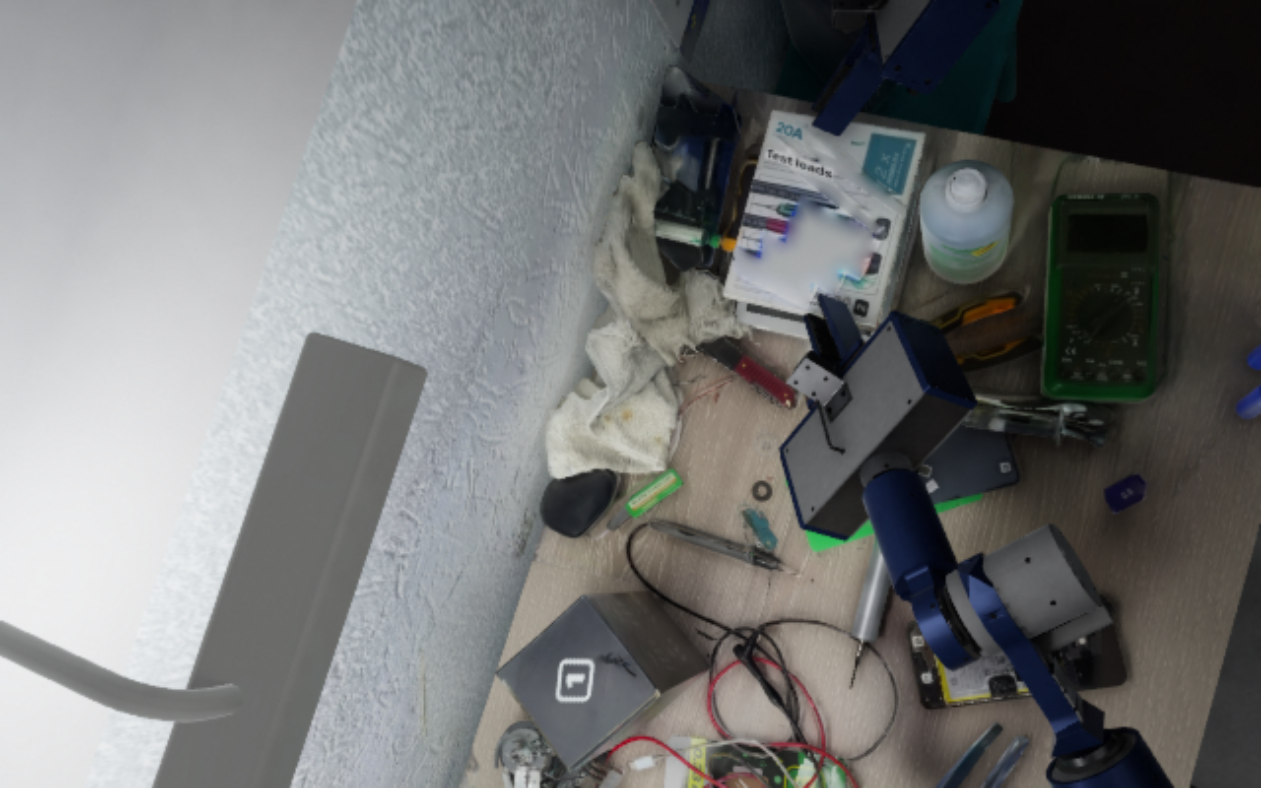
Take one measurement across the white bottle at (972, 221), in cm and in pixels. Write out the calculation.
Actual size ~ 6.7 cm
Edges: (920, 221), (1010, 221)
Apparent size = 1010 - 920 = 90 px
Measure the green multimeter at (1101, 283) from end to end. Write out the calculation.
Actual size ~ 17.7 cm
Edges: (1097, 401), (1105, 193)
Apparent size = sqrt((1105 - 1097)**2 + (401 - 193)**2) = 208 px
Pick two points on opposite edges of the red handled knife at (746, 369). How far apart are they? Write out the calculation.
Actual size ~ 10.3 cm
Edges: (701, 344), (797, 398)
Apparent size = sqrt((797 - 701)**2 + (398 - 344)**2) = 110 px
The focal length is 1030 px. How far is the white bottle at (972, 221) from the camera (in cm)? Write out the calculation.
Depth = focal length * actual size / apparent size = 1030 * 6.7 / 90 = 76.7 cm
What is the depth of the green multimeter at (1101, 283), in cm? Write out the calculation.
Depth = focal length * actual size / apparent size = 1030 * 17.7 / 208 = 87.6 cm
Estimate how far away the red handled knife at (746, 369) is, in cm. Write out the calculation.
Depth = focal length * actual size / apparent size = 1030 * 10.3 / 110 = 96.4 cm
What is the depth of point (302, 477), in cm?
35.6
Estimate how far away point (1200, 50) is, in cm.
160.0
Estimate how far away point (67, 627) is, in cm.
49.0
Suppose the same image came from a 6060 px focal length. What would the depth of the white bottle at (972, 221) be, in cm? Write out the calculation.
Depth = focal length * actual size / apparent size = 6060 * 6.7 / 90 = 451.1 cm
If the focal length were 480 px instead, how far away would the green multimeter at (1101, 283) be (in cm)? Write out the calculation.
Depth = focal length * actual size / apparent size = 480 * 17.7 / 208 = 40.8 cm
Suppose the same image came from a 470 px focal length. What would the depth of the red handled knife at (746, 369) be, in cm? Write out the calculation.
Depth = focal length * actual size / apparent size = 470 * 10.3 / 110 = 44.0 cm
